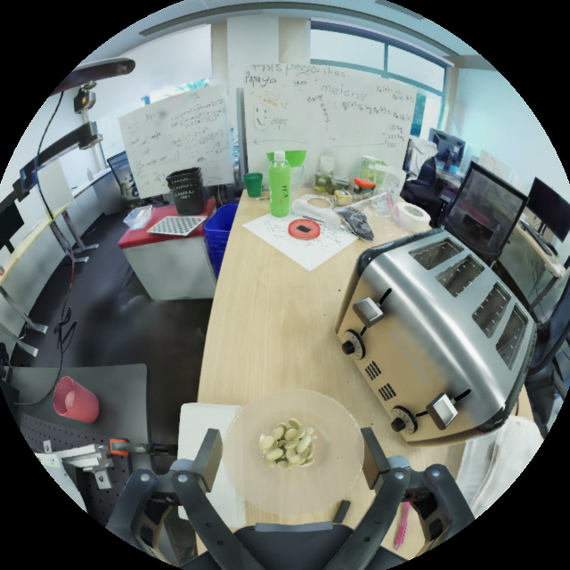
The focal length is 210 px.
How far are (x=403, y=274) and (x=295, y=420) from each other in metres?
0.19

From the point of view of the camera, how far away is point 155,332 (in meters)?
1.17

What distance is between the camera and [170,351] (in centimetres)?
108.6

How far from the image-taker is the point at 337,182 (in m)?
0.73

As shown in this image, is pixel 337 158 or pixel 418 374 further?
pixel 337 158

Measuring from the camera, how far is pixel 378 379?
0.846ft

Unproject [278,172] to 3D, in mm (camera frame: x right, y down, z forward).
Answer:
(-19, -315, 524)

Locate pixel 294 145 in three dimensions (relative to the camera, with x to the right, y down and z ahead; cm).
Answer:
(3.7, -55.7, 70.4)

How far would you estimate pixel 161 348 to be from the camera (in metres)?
1.09

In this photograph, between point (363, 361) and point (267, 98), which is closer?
point (363, 361)

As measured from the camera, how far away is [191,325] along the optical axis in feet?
3.99

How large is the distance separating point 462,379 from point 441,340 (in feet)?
0.15

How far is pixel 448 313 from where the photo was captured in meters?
0.17

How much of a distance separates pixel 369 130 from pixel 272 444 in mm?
985

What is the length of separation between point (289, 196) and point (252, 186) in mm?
202

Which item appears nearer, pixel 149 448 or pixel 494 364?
pixel 494 364

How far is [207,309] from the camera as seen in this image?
4.282 feet
